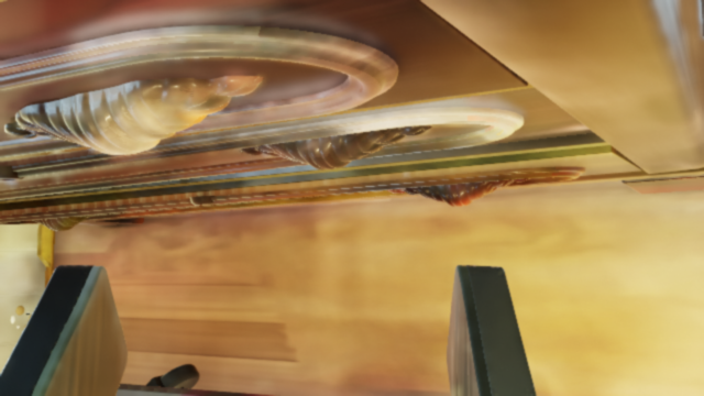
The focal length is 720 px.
[request] Can you tell me whether the spot at pixel (133, 309) or the spot at pixel (351, 266) is closer to the camera? Reply in plain English.
[reply] Closer: the spot at pixel (351, 266)
[request] Determine the distance from the spot at pixel (133, 309) to the spot at pixel (111, 232). Answer in mm. Reply in plain English.
[reply] Best guess: 146 millimetres.
[request] Which sits further from the lens, the spot at pixel (286, 26) or the spot at pixel (180, 359)? Reply in plain English.
[reply] The spot at pixel (180, 359), by depth.
[request] farther from camera: the spot at pixel (295, 69) or the spot at pixel (165, 340)? Reply in plain English.
[reply] The spot at pixel (165, 340), it's more distant.
[request] Work out how far the spot at pixel (286, 26) is from the spot at pixel (165, 340). Answer in mm. Reply in plain English.
[reply] Somewhere around 1069 millimetres.
[request] Roughly how far is the spot at pixel (180, 359) from the spot at pixel (295, 69) in the actual scene? Answer in mm. Reply in plain English.
[reply] Estimated: 1005 millimetres.
